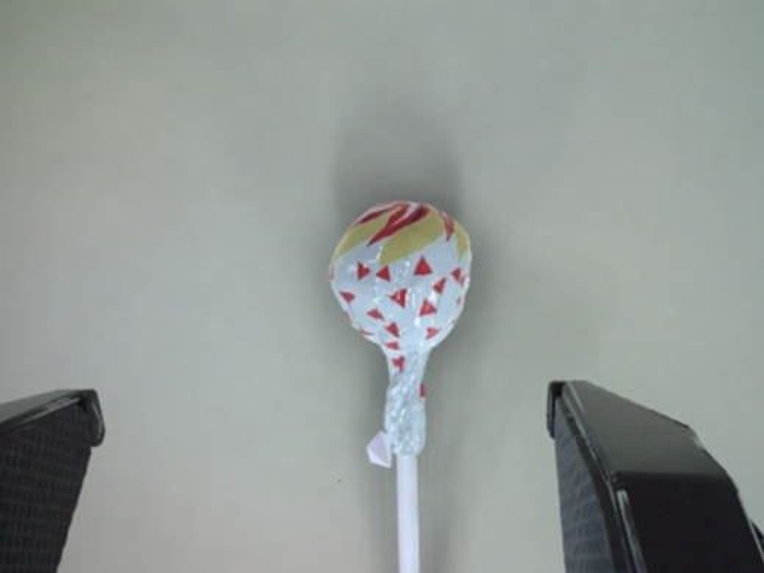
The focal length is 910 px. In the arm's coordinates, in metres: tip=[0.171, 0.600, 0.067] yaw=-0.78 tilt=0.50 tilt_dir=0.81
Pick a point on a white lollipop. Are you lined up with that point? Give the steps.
White lollipop: at (416, 256)
Going straight down, the gripper lands at: (398, 355)
Error right in the image ≈ 0.004 m
Error up in the image ≈ 0.017 m
Image right, in the arm's axes = (cos(yaw), sin(yaw)) = (cos(-0.78), sin(-0.78)) = (0.711, -0.703)
Image up, in the arm's axes = (-sin(yaw), cos(yaw)) = (0.703, 0.711)
Move = error right × image right + error up × image up = 0.004 × (0.711, -0.703) + 0.017 × (0.703, 0.711) = (0.015, 0.009) m
Goal = tip + move = (0.171, 0.600) + (0.015, 0.009) = (0.186, 0.609) m
Length of the move = √(0.015² + 0.009²) = 0.017 m
Lined up (within 0.02 m)? 0.017 < 0.02, so yes
